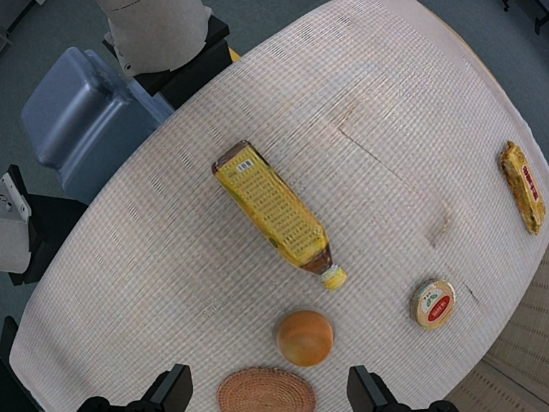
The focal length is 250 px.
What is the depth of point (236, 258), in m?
0.322
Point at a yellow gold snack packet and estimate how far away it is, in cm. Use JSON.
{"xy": [535, 209], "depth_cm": 28.6}
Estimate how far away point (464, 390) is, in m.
0.496
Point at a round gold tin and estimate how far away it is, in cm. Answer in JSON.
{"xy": [431, 312], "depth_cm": 29.3}
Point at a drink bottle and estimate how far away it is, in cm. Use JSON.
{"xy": [247, 179], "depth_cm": 27.0}
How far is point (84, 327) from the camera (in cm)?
31.3
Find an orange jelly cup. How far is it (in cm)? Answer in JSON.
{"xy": [312, 341], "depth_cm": 26.6}
